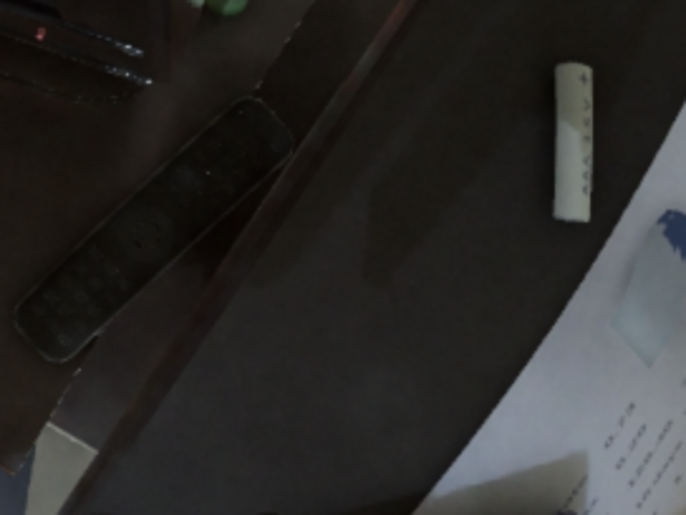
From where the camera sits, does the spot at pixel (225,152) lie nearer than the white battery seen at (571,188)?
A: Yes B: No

B: No

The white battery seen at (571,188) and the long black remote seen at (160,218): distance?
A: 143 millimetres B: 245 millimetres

B: 245 millimetres

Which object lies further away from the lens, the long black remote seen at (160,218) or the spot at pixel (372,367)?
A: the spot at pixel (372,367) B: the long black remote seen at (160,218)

B: the long black remote seen at (160,218)

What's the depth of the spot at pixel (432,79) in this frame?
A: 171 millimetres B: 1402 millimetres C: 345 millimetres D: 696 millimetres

A: 171 millimetres

